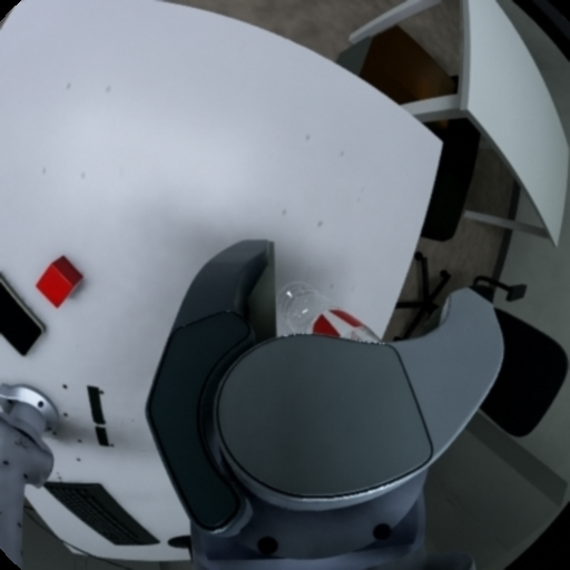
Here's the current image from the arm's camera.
The distance from the camera to the red cube at <55, 276> is 223 millimetres.
The distance from the camera to the keyboard at <79, 501> is 348 millimetres.
The distance from the camera to the surface at <60, 402> is 298 millimetres.
The distance from the camera to the surface at <92, 225> is 258 millimetres.
The distance from the camera to the surface at <310, 96> is 303 millimetres.
The distance from the camera to the surface at <53, 384> is 287 millimetres.
The front-to-back separation from the surface at <268, 529> back to the surface at <64, 429> is 272 millimetres.
Straight-line distance, the red cube at <55, 276> to the keyboard at <79, 501>: 586 millimetres.
